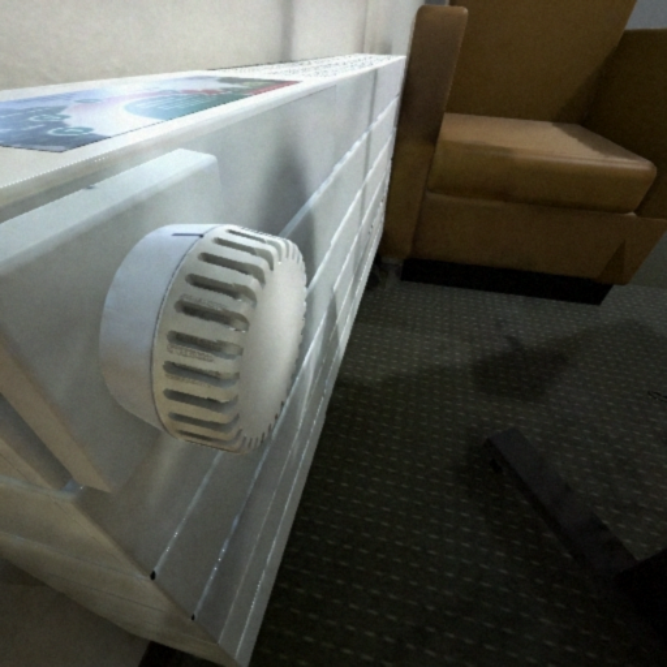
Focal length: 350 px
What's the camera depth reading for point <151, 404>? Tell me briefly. Roughly 3.0 inches from the viewpoint.
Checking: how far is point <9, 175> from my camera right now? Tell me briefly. Around 2.8 inches.
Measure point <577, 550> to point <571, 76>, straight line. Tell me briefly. 55.7 inches
